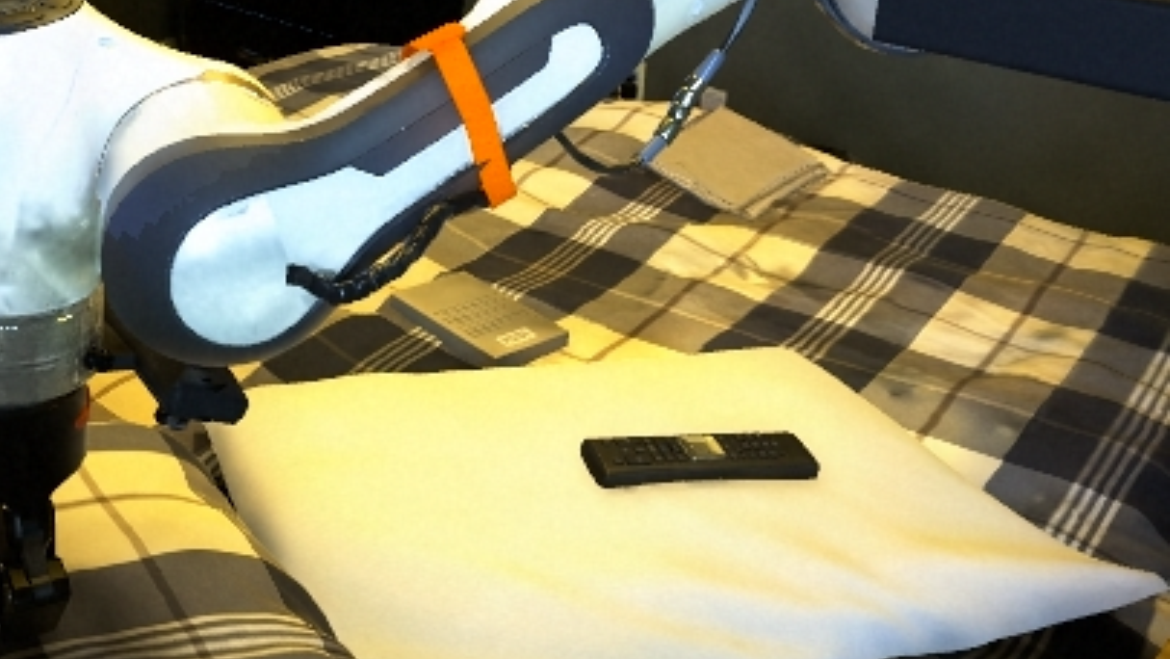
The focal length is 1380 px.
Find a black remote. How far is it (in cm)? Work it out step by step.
Location: (616, 463)
Edges: (583, 463), (811, 455)
Apparent span = sqrt((811 - 583)^2 + (463 - 455)^2) = 228 px
Physical span: about 19.3 cm
Depth = focal length * physical span / apparent span = 1380 * 19.3 / 228 = 116.8 cm
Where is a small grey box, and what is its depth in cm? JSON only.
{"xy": [483, 325], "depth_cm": 143.8}
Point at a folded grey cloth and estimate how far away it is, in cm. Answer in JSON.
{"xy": [743, 154], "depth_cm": 183.7}
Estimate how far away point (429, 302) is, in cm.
147.9
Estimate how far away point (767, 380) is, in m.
1.289
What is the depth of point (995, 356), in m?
1.427
